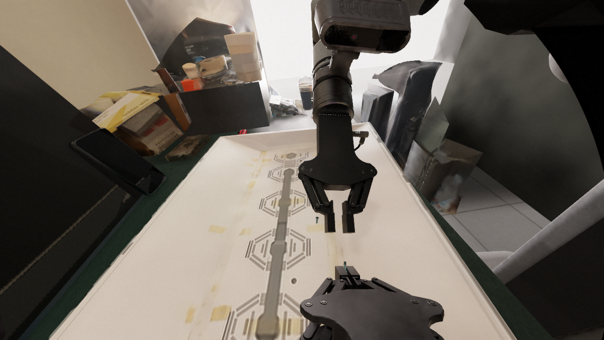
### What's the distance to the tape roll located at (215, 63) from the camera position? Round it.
The depth of the tape roll located at (215, 63) is 57 cm.

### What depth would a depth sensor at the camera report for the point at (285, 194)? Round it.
The depth at the point at (285, 194) is 33 cm.

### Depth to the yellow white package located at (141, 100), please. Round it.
The depth at the yellow white package located at (141, 100) is 54 cm.

